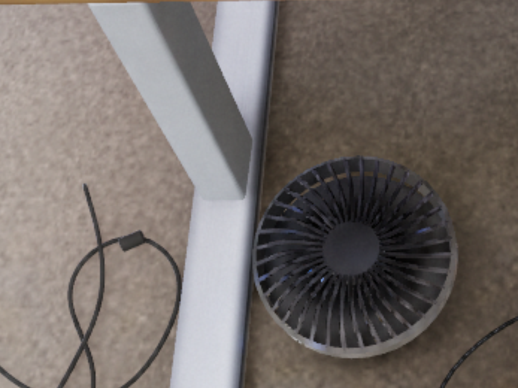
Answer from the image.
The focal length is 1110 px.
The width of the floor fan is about twenty-one centimetres.
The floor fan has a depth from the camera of one hundred ten centimetres.
